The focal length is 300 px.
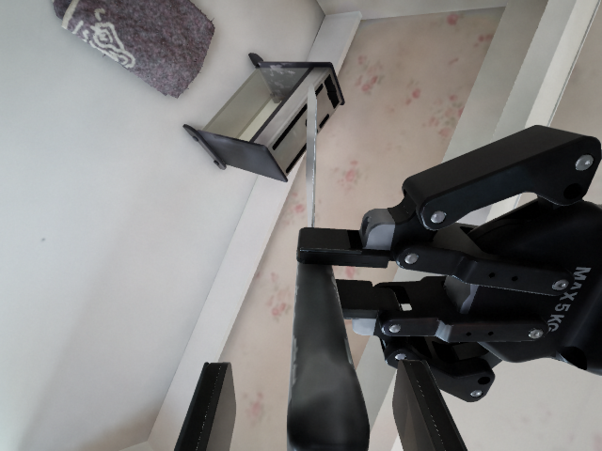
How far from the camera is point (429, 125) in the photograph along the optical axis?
59.5 centimetres

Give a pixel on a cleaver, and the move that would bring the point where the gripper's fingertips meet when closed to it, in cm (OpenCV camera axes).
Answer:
(344,424), offset (0.5, -0.5, -2.8)

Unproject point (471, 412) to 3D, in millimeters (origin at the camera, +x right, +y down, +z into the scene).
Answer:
(257, 281, 456)

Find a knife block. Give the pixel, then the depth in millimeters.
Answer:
[261,105], 548 millimeters

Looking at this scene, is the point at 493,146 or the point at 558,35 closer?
the point at 493,146

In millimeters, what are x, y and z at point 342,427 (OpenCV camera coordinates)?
(8, 40, 60)

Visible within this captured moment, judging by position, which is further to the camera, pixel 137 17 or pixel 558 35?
pixel 137 17

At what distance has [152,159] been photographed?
21.65 inches

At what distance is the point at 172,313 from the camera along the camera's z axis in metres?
0.689

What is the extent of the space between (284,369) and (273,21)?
745mm

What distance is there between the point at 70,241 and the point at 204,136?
11.17 inches

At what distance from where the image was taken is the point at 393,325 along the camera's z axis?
0.439 ft

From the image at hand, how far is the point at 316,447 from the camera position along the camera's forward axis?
0.059 metres

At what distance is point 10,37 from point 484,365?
0.586 meters

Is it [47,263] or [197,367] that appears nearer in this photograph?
[47,263]

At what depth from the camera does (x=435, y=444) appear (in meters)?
0.061

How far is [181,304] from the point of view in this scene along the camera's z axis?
699 millimetres

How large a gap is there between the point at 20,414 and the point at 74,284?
24.0 cm

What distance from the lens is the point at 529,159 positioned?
0.328 feet
